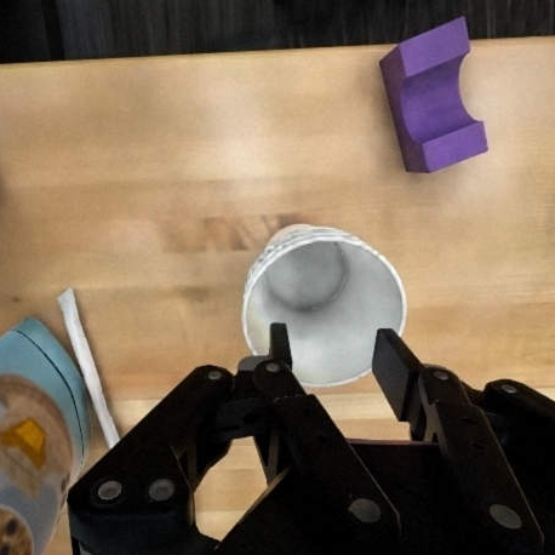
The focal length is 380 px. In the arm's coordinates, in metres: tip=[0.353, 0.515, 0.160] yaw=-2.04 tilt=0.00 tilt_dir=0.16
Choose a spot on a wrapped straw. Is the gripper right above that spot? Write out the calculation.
Wrapped straw: at (72, 312)
Where the gripper would land: (304, 279)
Gap right in the image: about -0.179 m
Gap up in the image: about -0.043 m
Image right, in the arm's axes = (cos(yaw), sin(yaw)) = (cos(-2.04), sin(-2.04)) = (-0.452, -0.892)
Image up, in the arm's axes = (-sin(yaw), cos(yaw)) = (0.892, -0.452)
Move = gap right * image right + gap up * image up = -0.179 * (-0.452, -0.892) + (-0.043) * (0.892, -0.452) = (0.043, 0.179) m
New position = tip + move = (0.353, 0.515) + (0.043, 0.179) = (0.396, 0.694) m
Distance to move = sqrt(0.043^2 + 0.179^2) = 0.184 m
Lined up (within 0.02 m)? 0.184 >= 0.02, so no
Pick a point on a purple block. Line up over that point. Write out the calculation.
Purple block: at (422, 97)
Where the gripper would land: (304, 279)
Gap right in the image: about 0.066 m
Gap up in the image: about 0.119 m
Image right, in the arm's axes = (cos(yaw), sin(yaw)) = (cos(-2.04), sin(-2.04)) = (-0.452, -0.892)
Image up, in the arm's axes = (-sin(yaw), cos(yaw)) = (0.892, -0.452)
Move = gap right * image right + gap up * image up = 0.066 * (-0.452, -0.892) + 0.119 * (0.892, -0.452) = (0.076, -0.113) m
New position = tip + move = (0.353, 0.515) + (0.076, -0.113) = (0.429, 0.402) m
Distance to move = sqrt(0.076^2 + (-0.113)^2) = 0.136 m
Already lined up (within 0.02 m)? 0.136 >= 0.02, so no
